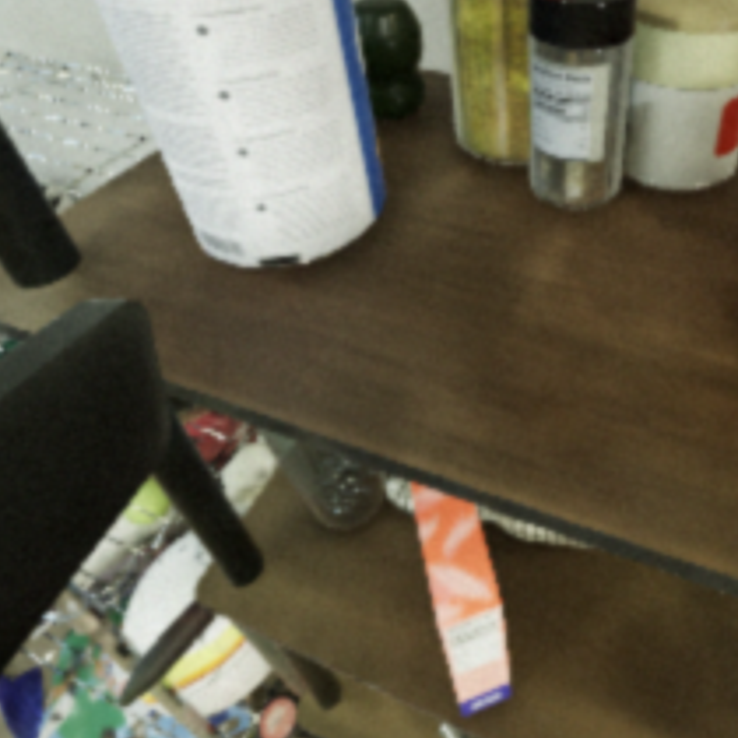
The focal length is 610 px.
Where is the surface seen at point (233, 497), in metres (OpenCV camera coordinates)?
(-0.163, 0.140, 1.063)

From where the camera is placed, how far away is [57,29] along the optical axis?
0.821 meters

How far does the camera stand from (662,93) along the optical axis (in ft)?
0.847

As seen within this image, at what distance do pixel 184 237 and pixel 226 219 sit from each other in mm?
58

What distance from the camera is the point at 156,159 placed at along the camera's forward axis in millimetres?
401

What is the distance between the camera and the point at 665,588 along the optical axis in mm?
525

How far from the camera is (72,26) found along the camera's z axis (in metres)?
0.801

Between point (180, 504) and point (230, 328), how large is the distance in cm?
23.4

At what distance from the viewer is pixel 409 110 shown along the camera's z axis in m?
0.380

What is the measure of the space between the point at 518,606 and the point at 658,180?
1.225 feet

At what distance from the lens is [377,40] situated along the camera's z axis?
1.111 feet

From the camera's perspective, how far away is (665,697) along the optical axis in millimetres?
490

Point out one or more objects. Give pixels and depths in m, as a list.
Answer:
- pink sugar box [472, 630]: 0.407 m
- container [237, 86]: 0.239 m

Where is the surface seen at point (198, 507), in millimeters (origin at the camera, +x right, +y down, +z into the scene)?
(-101, 73, 515)
